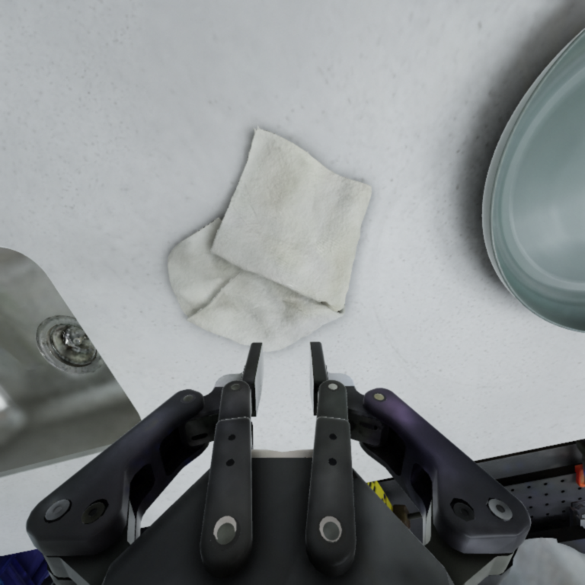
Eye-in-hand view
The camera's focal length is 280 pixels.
Comparing how far the towel seen at (279, 215) and the sink strainer seen at (71, 344) are from the camera, the farther is the sink strainer.
The estimated depth of the spot at pixel (144, 135) from the camera is 23 cm.
In the comparison between the spot at pixel (22, 305) and the spot at pixel (252, 167), the closer to the camera is the spot at pixel (252, 167).
In camera coordinates, the spot at pixel (121, 46) has a depth of 21 cm.
The photo places the spot at pixel (428, 65) at a depth of 21 cm.
The distance between the camera and the spot at pixel (507, 182) comes out to 23 cm.
From where the picture was taken, the spot at pixel (234, 415) is about 11 cm away.
